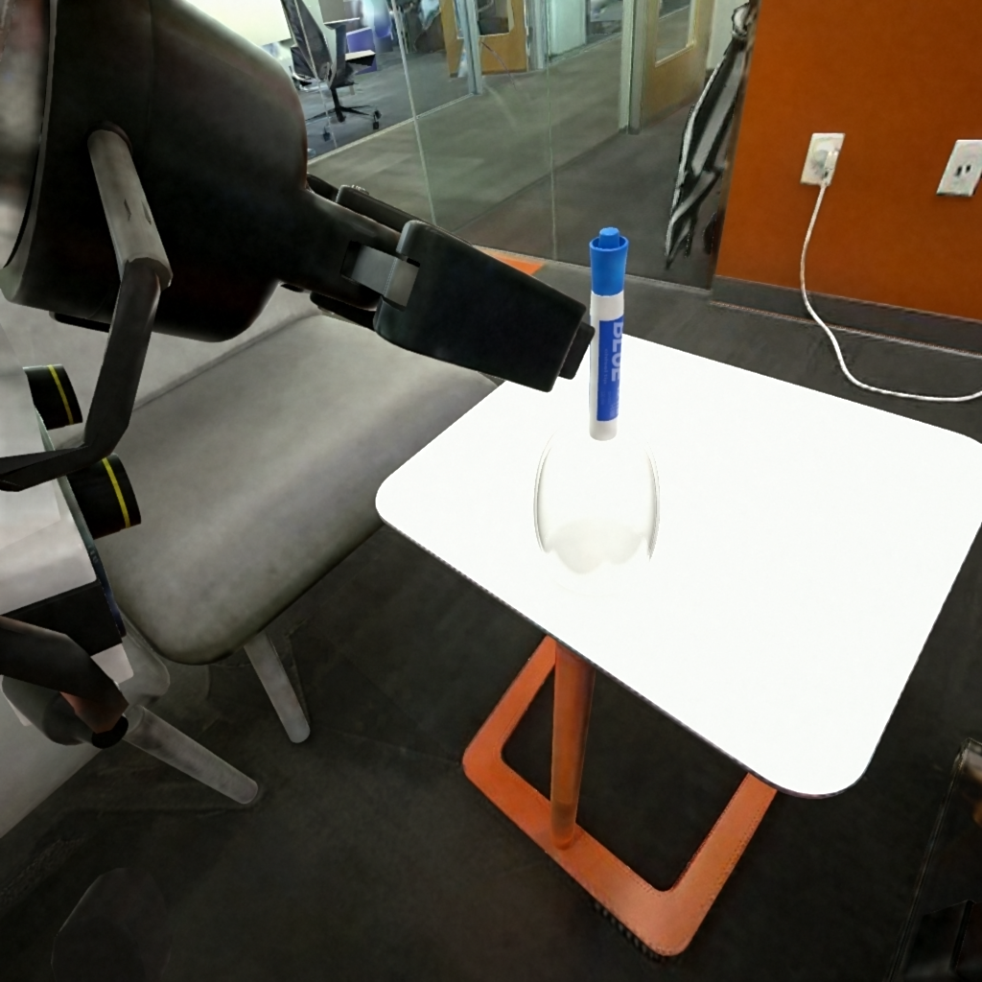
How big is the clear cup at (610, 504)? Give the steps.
Real size: about 8.3 cm
Edges: (533, 504), (660, 504)
Size in pixels = 660 - 533 = 127 px
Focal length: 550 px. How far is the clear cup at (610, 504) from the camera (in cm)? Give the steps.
Depth = focal length * real size / size in pixels = 550 * 8.3 / 127 = 35.9 cm
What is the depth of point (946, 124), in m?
1.273
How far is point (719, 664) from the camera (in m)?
0.348
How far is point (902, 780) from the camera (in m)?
0.832
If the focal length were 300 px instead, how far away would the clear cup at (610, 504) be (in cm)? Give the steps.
Depth = focal length * real size / size in pixels = 300 * 8.3 / 127 = 19.6 cm
